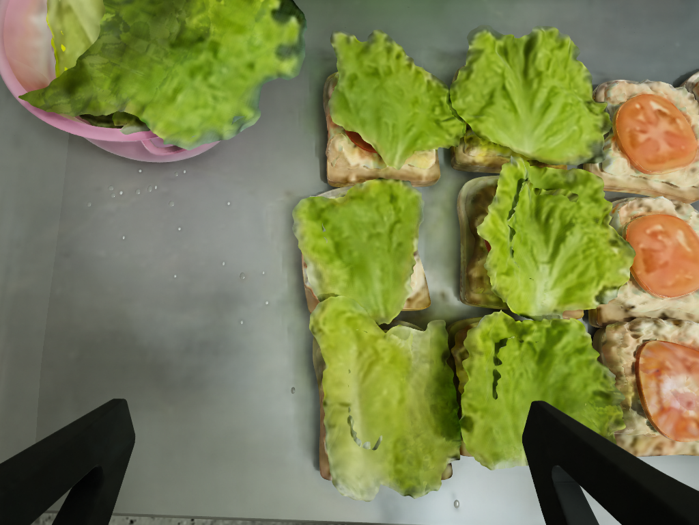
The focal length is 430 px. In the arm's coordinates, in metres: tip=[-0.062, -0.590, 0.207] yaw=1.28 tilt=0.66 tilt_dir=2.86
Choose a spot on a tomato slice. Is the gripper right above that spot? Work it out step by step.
Tomato slice: at (652, 132)
Where the gripper would land: (331, 381)
Offset right in the image ≈ 0.239 m
Offset up in the image ≈ 0.184 m
Image right, in the arm's axes = (cos(yaw), sin(yaw)) = (cos(1.28), sin(1.28)) = (0.287, 0.958)
Image up, in the arm's axes = (-sin(yaw), cos(yaw)) = (-0.958, 0.287)
Move = offset right * image right + offset up * image up = 0.239 * (0.287, 0.958) + 0.184 * (-0.958, 0.287) = (-0.108, 0.282) m
Target = tip + move = (-0.062, -0.590) + (-0.108, 0.282) = (-0.170, -0.308) m
Distance to move = sqrt((-0.108)^2 + 0.282^2) = 0.302 m
Lined up (within 0.02 m)? 0.302 >= 0.02, so no
